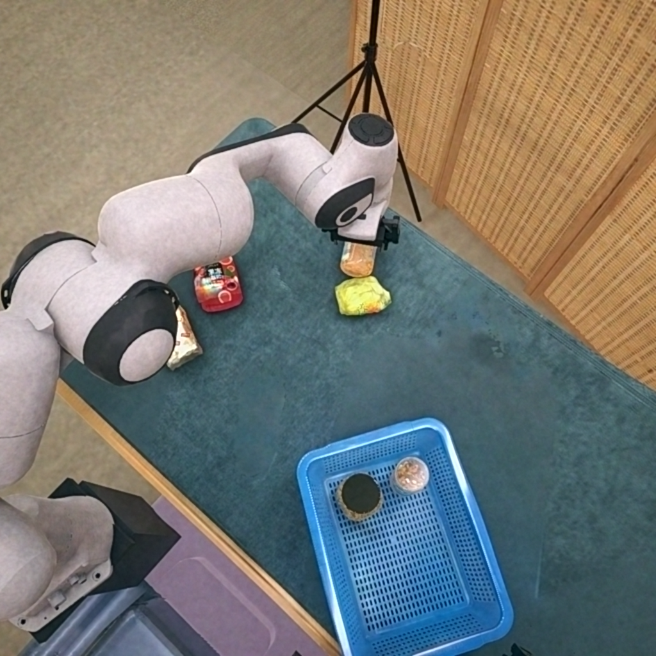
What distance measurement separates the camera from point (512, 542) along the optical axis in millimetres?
1012

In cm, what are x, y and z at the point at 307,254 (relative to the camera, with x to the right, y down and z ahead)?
(-4.4, -15.5, 121.8)

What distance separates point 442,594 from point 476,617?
0.227 ft

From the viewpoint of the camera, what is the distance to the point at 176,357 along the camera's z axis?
3.608ft

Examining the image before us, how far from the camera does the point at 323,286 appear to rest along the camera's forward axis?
3.908 ft

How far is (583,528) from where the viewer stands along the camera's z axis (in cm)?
102.0

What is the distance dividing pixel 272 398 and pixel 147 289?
0.542 metres

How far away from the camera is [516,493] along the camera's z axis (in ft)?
3.417

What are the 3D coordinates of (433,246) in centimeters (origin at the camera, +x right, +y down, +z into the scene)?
(22.5, -17.4, 122.4)

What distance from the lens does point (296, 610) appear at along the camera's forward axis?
3.215ft

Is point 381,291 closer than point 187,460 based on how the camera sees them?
No

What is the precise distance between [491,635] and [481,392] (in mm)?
419

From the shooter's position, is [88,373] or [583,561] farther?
[88,373]

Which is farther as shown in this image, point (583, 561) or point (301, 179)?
point (583, 561)

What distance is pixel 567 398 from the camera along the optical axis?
3.624ft

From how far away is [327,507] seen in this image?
1.021 meters

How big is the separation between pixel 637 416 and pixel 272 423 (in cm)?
69.4
